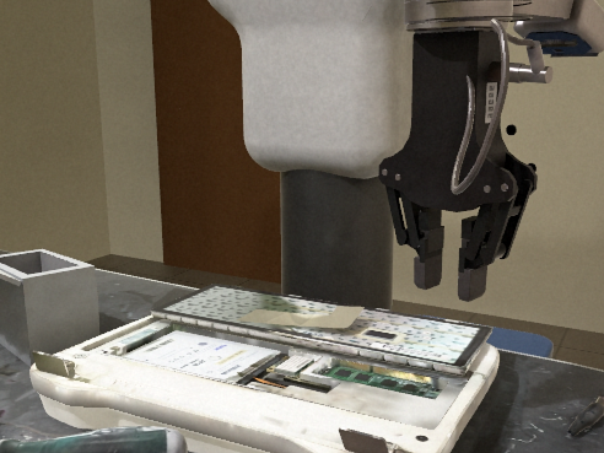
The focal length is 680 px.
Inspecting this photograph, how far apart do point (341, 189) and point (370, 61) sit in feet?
0.440

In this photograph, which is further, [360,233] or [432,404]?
[360,233]

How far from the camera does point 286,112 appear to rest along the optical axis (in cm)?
69.6

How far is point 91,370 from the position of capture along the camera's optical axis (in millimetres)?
444

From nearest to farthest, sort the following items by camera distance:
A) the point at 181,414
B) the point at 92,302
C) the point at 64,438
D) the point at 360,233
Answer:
the point at 64,438 < the point at 181,414 < the point at 92,302 < the point at 360,233

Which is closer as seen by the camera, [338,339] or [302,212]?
[338,339]

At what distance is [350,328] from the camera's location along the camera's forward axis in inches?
20.42

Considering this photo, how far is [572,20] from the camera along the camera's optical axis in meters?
0.420

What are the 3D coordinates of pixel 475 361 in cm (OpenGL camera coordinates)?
(12.1, -9.4, -47.2)

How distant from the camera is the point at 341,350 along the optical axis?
0.483 meters

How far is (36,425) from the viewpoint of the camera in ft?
1.421

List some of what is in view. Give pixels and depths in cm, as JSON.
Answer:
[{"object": "green grey screwdriver", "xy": [124, 451], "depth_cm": 35.2}, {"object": "flat patterned panel", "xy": [465, 344], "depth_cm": 48.9}, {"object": "grey cardboard box", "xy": [36, 286], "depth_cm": 51.1}]

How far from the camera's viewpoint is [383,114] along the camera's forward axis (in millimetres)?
659

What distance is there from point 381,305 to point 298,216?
13.6 centimetres

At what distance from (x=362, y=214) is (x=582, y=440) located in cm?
35.3

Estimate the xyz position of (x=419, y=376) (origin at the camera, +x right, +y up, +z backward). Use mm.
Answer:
(79, -101, -457)

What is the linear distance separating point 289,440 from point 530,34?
0.976ft

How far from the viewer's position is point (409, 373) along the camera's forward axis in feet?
1.510
